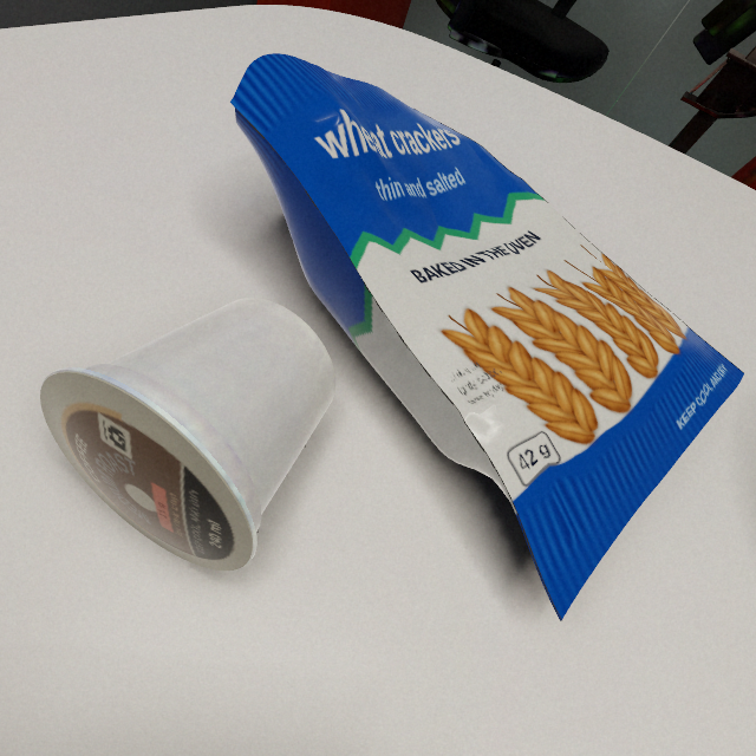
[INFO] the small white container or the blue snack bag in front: The small white container.
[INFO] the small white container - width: 4.0 centimetres.
